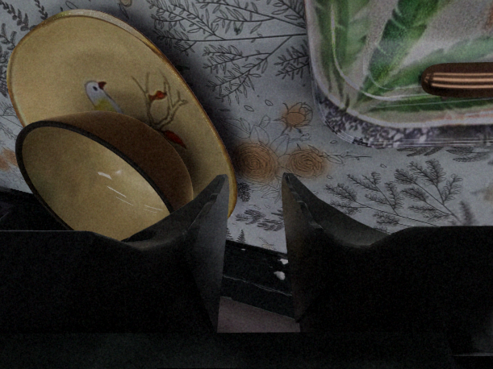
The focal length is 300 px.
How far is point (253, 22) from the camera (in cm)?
17.5
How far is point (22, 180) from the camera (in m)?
0.400
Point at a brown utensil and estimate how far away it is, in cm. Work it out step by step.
Position in the image: (442, 82)
Edge pixels: (485, 62), (487, 97)
Apparent size = sqrt((487 - 485)^2 + (97 - 62)^2) = 35 px
True size: about 1.7 cm
Depth = focal length * true size / apparent size = 300 * 1.7 / 35 = 14.6 cm
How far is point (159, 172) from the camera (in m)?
0.180
